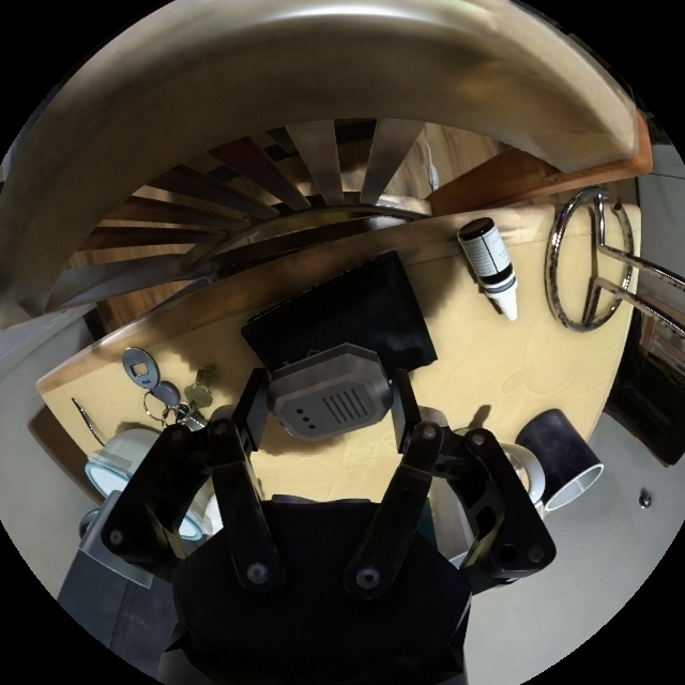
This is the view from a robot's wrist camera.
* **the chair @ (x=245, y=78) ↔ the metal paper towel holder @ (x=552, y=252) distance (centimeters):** 21.2
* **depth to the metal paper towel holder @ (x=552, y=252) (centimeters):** 14.7
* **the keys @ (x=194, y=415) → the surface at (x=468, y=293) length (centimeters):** 26.3
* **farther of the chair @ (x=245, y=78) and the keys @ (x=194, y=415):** keys
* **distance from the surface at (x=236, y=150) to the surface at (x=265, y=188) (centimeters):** 9.2
